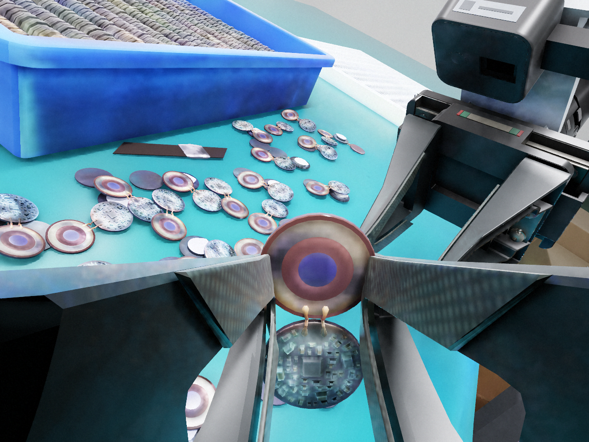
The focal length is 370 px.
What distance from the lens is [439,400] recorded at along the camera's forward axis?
63 mm

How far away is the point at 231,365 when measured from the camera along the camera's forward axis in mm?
69

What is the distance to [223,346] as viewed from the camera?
3.9 centimetres

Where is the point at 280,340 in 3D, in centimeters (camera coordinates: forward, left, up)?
(8.4, 0.3, -2.7)

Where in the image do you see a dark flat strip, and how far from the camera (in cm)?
[126,147], 30.7 cm

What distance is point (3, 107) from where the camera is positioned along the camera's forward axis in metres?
0.232

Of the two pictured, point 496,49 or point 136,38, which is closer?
point 496,49

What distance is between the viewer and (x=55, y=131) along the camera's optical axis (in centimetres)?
25.5

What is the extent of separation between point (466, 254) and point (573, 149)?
0.241ft

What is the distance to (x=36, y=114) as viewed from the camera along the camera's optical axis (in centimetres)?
23.7

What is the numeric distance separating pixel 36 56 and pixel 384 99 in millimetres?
649

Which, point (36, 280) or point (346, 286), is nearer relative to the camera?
point (36, 280)

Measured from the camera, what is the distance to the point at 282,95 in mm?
512

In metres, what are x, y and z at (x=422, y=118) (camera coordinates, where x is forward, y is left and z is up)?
(0.202, -0.070, 0.056)

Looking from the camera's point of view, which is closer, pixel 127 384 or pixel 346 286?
pixel 127 384

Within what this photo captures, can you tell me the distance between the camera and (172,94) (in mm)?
330

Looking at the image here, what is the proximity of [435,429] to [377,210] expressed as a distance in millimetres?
137

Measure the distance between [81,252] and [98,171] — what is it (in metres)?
0.083
